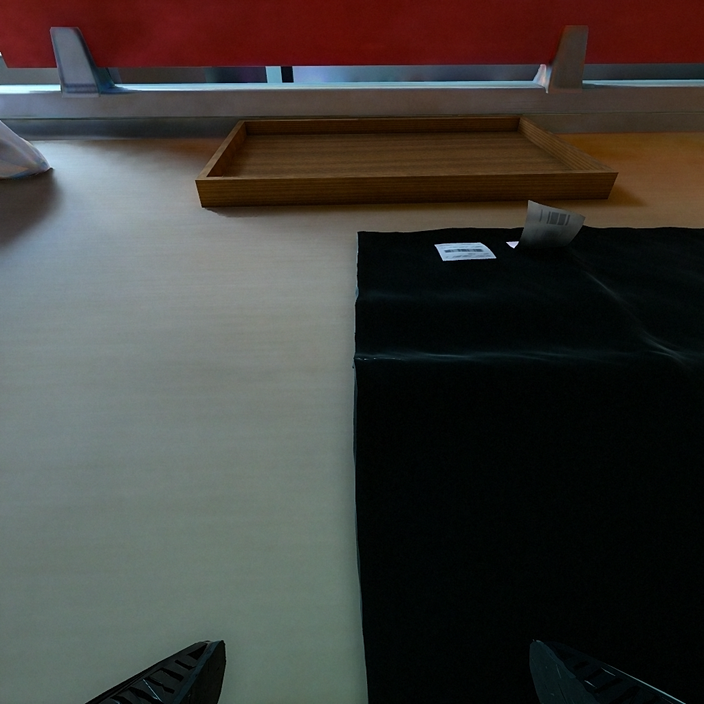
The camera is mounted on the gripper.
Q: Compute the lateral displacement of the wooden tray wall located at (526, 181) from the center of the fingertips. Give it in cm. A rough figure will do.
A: 16 cm right
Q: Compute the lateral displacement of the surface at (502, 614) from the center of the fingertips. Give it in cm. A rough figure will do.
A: 4 cm right
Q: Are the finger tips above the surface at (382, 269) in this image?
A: No
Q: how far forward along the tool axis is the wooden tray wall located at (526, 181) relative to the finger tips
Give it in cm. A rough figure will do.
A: 29 cm
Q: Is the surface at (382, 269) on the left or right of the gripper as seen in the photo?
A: Right
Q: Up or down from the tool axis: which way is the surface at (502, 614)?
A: Down
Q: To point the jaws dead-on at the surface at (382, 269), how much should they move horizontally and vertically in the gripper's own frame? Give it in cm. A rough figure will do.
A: 2 cm right, 12 cm up
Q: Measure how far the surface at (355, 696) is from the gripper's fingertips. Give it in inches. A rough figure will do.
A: 1 in
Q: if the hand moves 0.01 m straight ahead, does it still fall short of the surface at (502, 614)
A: Yes
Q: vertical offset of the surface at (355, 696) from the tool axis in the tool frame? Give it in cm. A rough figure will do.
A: 3 cm down
